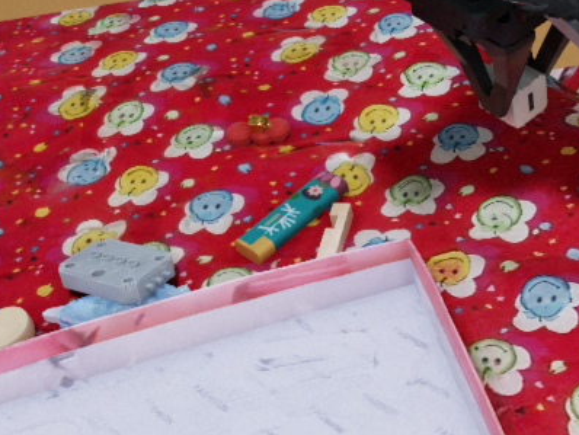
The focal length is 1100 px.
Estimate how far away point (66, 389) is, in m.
0.594
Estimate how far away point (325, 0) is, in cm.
87.3
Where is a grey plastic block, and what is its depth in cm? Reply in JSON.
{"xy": [134, 268], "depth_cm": 63.0}
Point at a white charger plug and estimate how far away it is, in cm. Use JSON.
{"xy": [533, 99], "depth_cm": 60.0}
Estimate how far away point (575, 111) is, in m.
0.716
